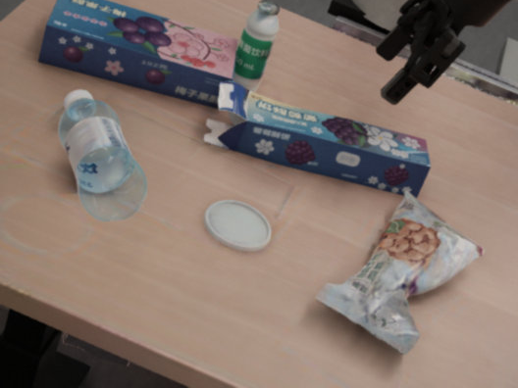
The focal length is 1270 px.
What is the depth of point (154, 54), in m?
1.39
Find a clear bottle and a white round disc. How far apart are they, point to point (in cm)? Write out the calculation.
Clear bottle: pixel (81, 135), depth ≈ 122.4 cm
White round disc: pixel (234, 225), depth ≈ 127.1 cm
Offset across the image ≈ 17.0 cm
Depth offset = 127.1 − 122.4 = 4.7 cm
Distance = √(offset across the image² + depth offset²) = √(17.0² + 4.7²) = 17.6 cm
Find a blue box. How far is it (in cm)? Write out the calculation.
Location: (386, 161)
Opposite edges: (228, 114), (427, 175)
Size in the image = √((427 − 228)² + (175 − 114)²) = 208 px
True size ≈ 23.1 cm
Depth = focal length × true size ÷ size in the image = 1270 × 23.1 ÷ 208 = 141.0 cm
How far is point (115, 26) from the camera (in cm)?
140.9
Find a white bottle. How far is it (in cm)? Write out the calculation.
Location: (247, 73)
Opposite edges: (240, 39), (271, 50)
Size in the image = √((271 − 240)² + (50 − 39)²) = 33 px
True size ≈ 3.7 cm
Depth = focal length × true size ÷ size in the image = 1270 × 3.7 ÷ 33 = 142.4 cm
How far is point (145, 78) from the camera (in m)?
1.41
